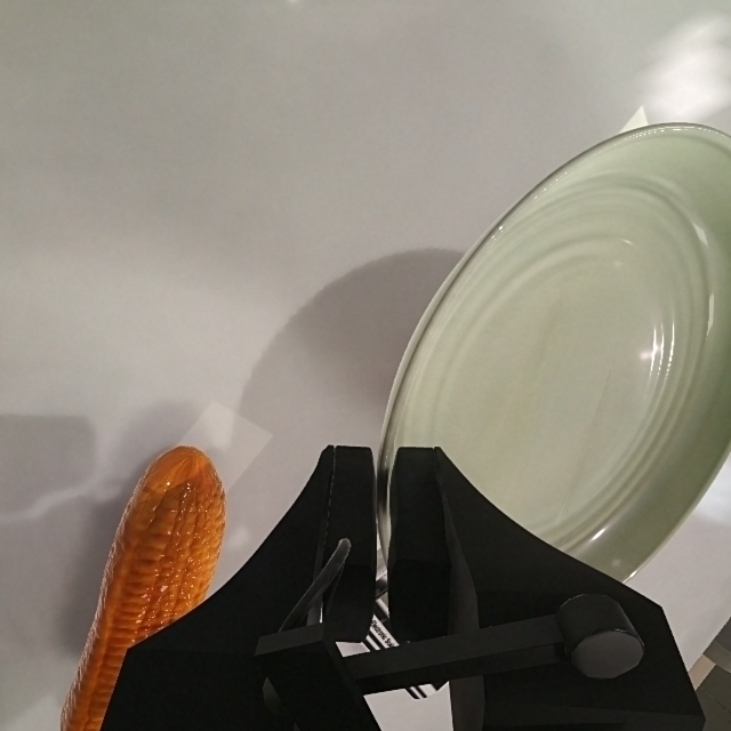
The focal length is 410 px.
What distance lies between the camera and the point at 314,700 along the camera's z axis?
0.040m

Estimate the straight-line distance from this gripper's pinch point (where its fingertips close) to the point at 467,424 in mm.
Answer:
44

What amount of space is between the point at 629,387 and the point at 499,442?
0.242 feet

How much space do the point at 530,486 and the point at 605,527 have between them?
0.065m

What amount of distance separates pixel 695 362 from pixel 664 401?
2.2 centimetres

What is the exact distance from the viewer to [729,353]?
18.8cm

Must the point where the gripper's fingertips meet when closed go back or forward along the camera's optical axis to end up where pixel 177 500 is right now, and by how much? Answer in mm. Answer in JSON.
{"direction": "forward", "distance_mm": 29}

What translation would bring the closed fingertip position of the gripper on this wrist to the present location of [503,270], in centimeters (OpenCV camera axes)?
(3.9, -6.3, 1.3)

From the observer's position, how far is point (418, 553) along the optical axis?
0.251 ft

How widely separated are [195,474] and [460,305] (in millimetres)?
113

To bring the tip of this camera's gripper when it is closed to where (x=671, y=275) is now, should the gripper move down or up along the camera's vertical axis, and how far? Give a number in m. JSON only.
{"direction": "up", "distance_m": 0.069}

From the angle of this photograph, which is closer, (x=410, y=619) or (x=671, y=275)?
(x=410, y=619)

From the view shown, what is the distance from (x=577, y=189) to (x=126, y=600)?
20.6cm

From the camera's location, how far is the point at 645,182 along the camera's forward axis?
0.138 m

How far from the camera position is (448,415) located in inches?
5.62

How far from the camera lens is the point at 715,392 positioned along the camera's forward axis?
0.196 metres

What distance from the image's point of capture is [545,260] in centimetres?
13.8

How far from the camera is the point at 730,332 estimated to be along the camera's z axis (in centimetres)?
18.4

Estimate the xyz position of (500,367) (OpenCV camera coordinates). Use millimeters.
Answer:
(48, 1, 145)

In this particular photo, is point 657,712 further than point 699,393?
No

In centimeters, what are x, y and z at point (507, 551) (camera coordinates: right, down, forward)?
(2.3, 3.0, 6.6)

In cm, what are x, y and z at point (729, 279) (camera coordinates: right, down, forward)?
(15.4, -3.6, 17.2)

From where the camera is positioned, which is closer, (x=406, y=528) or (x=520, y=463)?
(x=406, y=528)

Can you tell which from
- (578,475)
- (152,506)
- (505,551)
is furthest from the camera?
(578,475)

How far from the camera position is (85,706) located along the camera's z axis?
151mm

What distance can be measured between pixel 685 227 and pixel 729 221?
0.54 inches

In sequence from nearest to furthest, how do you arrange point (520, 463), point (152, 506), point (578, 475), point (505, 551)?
point (505, 551), point (152, 506), point (520, 463), point (578, 475)
